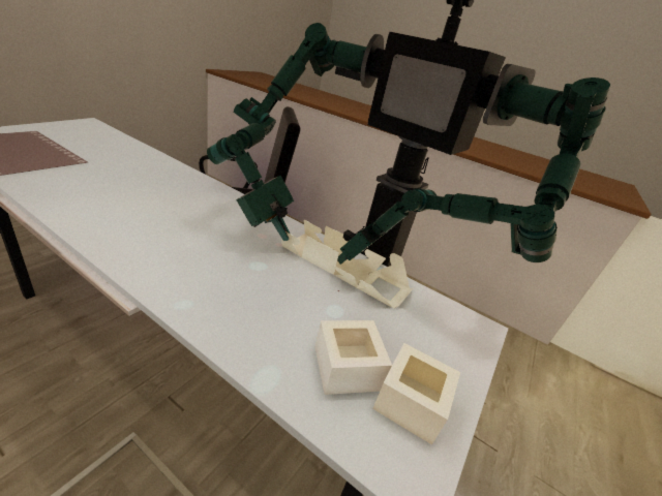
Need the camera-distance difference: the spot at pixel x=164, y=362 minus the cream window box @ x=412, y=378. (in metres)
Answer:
The distance from the camera to the spot at pixel x=164, y=362 minus the distance to the cream window box @ x=412, y=378 comes out to 0.96 m.
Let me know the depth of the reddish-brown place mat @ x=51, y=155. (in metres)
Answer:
Relative to the camera, the reddish-brown place mat @ x=51, y=155 sits at a depth of 1.34 m.
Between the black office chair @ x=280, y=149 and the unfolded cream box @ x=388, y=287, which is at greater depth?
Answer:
Ranking the black office chair @ x=280, y=149 and the unfolded cream box @ x=388, y=287 by depth, the farther comes out as the black office chair.
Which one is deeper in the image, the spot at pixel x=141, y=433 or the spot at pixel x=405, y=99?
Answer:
Of the spot at pixel x=405, y=99 and the spot at pixel x=141, y=433, the one with the larger depth is the spot at pixel x=141, y=433.
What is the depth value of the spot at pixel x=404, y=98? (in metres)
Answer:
The depth at the spot at pixel x=404, y=98 is 1.09 m.
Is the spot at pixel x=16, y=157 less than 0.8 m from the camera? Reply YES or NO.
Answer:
NO.
